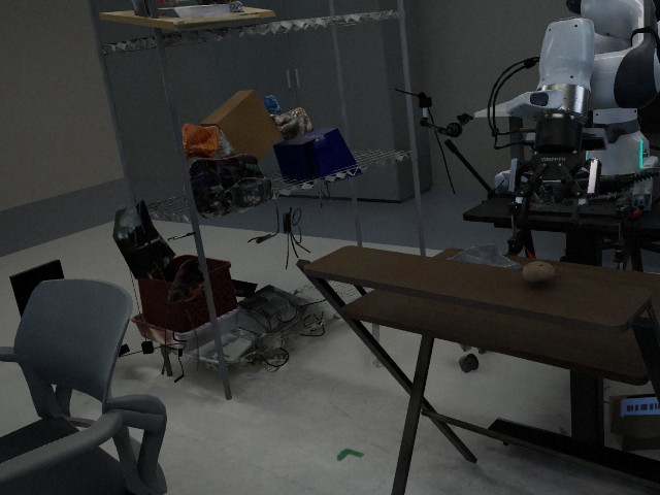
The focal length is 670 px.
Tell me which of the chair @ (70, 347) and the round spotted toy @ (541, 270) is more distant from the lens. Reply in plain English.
That's the chair.
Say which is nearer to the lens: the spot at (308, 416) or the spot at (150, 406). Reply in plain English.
The spot at (150, 406), it seems.
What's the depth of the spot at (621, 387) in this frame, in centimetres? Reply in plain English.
The camera is 233 centimetres from the spot at (621, 387).
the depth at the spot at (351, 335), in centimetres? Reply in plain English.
I'd say 302 centimetres.
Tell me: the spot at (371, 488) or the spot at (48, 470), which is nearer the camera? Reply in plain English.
That would be the spot at (48, 470).
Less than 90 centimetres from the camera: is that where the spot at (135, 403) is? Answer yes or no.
no
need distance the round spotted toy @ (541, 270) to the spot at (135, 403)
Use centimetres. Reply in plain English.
Around 79 centimetres.
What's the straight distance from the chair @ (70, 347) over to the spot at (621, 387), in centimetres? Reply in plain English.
Approximately 180 centimetres.
